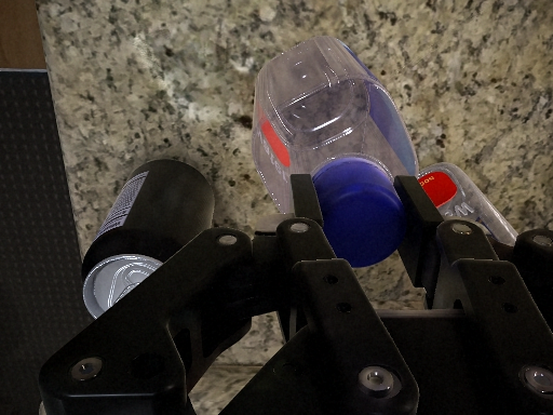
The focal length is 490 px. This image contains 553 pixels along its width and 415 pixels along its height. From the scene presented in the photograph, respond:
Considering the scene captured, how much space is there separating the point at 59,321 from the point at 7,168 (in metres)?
0.544

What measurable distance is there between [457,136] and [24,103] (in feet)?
3.974

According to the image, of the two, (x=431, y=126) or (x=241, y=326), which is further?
(x=431, y=126)

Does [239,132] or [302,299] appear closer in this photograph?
[302,299]

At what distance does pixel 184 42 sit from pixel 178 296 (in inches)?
10.10

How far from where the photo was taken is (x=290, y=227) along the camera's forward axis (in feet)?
0.415

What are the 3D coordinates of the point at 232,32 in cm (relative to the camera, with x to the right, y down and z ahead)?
(-2.8, -11.2, 31.8)

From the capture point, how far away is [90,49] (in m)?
0.321

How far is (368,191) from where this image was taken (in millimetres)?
146

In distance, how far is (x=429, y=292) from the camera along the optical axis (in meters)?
0.136

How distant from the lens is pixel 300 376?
8.5 cm

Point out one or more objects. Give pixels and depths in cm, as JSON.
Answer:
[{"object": "transparent bottle", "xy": [297, 96], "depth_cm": 19.3}]

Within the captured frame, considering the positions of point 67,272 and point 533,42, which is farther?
point 67,272

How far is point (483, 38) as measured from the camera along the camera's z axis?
0.324m

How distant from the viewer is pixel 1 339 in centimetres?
163.5

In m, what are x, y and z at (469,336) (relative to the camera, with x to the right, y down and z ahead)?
(0.037, 0.025, 0.094)

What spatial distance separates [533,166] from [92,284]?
317mm

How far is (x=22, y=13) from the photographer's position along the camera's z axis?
1161 mm
